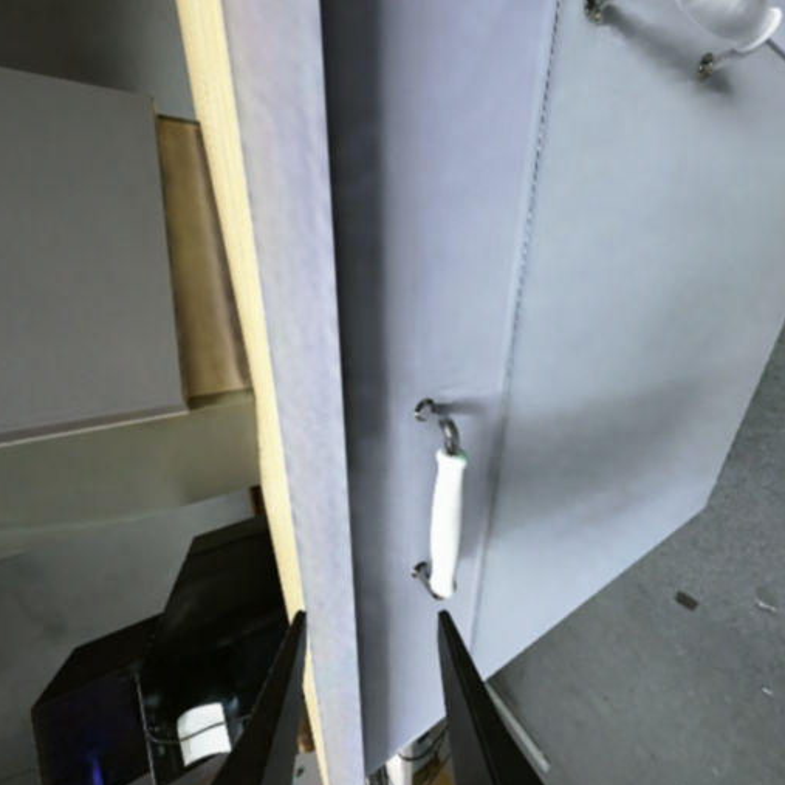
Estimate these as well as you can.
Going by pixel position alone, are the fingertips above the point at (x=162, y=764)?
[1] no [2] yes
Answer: 2
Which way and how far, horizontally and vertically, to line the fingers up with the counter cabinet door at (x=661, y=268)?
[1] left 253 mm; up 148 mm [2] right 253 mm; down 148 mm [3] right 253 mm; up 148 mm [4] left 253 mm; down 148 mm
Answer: 3
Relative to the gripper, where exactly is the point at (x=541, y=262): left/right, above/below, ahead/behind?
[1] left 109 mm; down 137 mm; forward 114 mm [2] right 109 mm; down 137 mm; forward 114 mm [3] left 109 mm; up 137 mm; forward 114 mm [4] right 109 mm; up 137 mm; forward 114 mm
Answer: 4
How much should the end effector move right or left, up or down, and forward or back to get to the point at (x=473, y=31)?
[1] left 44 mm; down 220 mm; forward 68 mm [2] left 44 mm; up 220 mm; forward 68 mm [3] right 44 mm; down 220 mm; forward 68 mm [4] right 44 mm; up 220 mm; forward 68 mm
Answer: 4
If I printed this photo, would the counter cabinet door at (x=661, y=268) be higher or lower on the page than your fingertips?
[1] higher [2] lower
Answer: 1
